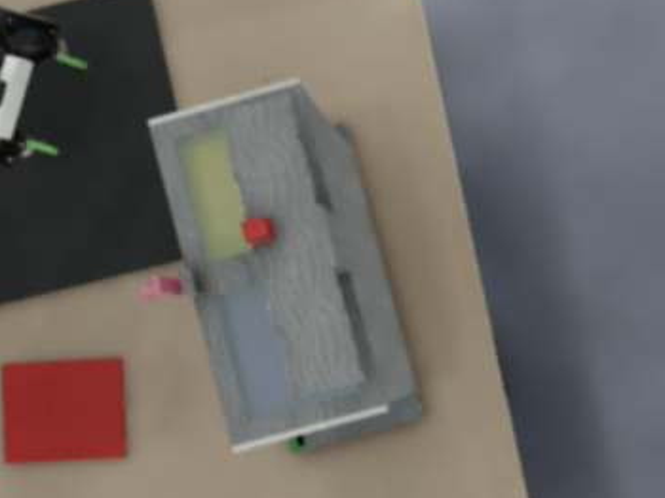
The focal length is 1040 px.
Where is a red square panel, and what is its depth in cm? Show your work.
Pixel: (92, 405)
Edge pixels: (3, 413), (123, 407)
Apparent span = √((123 − 3)² + (413 − 407)²) = 120 px
Actual span ≈ 13.7 cm
Depth = focal length × actual span ÷ apparent span = 1040 × 13.7 ÷ 120 = 118.7 cm
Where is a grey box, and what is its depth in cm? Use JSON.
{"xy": [268, 225], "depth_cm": 78.8}
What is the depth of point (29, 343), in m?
1.183
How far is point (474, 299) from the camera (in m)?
1.158
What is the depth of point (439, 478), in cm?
115.2
